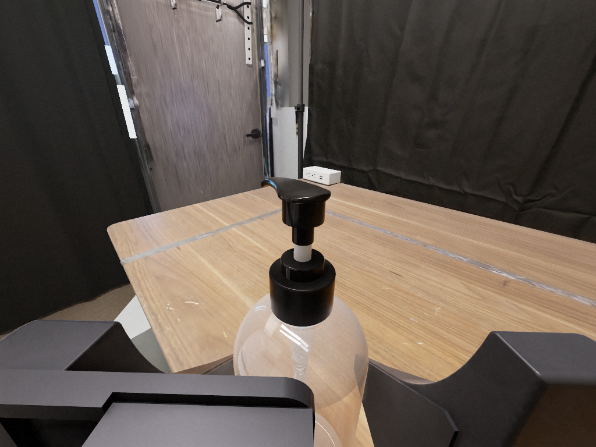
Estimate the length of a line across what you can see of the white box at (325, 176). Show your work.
Actual size ≈ 15.5 cm
Edges: (303, 172), (340, 179)
Size in pixels = √((340 - 303)² + (179 - 172)²) = 38 px
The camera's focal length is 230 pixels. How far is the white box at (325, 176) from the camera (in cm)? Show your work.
Distance = focal length · actual size / size in pixels = 230 · 15.5 / 38 = 93.8 cm
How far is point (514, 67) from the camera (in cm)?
52.2
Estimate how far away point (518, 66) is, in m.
0.516
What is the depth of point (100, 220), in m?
1.460
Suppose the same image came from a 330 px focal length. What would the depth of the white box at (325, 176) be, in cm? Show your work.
Distance = focal length · actual size / size in pixels = 330 · 15.5 / 38 = 134.6 cm
